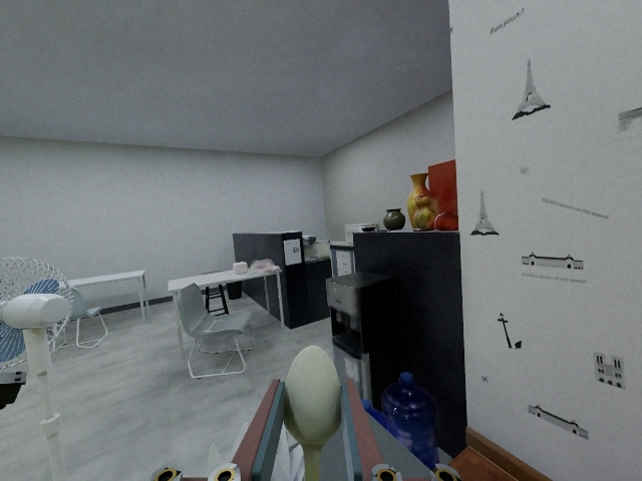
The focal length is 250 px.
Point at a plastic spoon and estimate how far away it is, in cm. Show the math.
Pixel: (316, 369)
Opposite edges: (284, 413), (340, 413)
Span in pixels = 340 - 284 = 56 px
Physical span ≈ 3.1 cm
Depth = focal length * physical span / span in pixels = 250 * 3.1 / 56 = 13.8 cm
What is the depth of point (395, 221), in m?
1.648
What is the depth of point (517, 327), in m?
1.005
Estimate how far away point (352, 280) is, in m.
1.505
